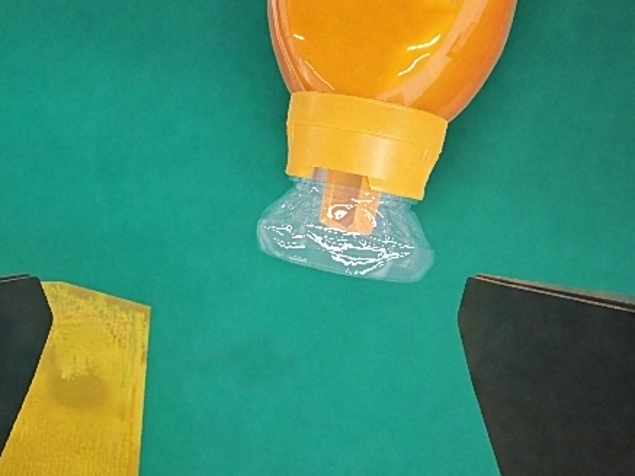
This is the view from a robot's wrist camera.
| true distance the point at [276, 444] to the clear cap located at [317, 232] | 12.1 cm. |
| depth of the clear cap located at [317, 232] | 20.5 cm. |
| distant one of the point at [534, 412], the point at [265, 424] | The point at [265, 424]. |
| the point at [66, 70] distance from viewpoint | 31.6 cm. |
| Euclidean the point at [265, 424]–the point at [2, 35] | 23.6 cm. |
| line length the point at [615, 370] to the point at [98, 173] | 28.4 cm. |
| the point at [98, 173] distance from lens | 31.1 cm. |
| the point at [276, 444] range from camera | 28.3 cm. |
